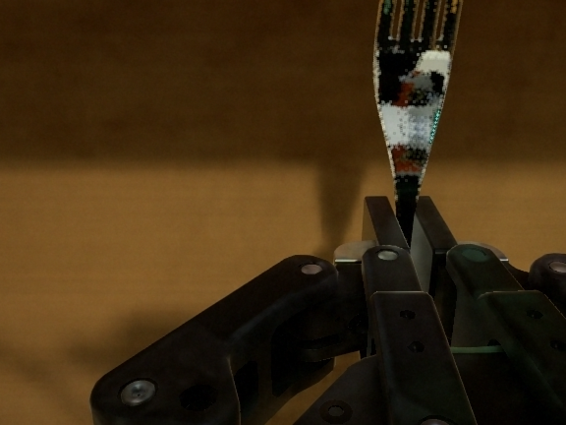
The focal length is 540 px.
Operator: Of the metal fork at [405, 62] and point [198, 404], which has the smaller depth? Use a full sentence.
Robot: Of the metal fork at [405, 62] and point [198, 404], the lower depth value goes to point [198, 404].
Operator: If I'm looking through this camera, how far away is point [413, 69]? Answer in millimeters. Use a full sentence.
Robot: Measured from the camera, point [413, 69] is 146 millimeters away.
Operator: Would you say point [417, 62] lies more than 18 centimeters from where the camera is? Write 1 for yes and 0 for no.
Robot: 0
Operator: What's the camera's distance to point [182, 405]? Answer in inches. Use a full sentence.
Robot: The z-distance from the camera to point [182, 405] is 3.4 inches.
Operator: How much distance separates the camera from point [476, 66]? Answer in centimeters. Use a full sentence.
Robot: The camera is separated from point [476, 66] by 22.6 centimeters.
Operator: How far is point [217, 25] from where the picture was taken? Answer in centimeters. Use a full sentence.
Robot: From where the picture was taken, point [217, 25] is about 22.3 centimeters away.
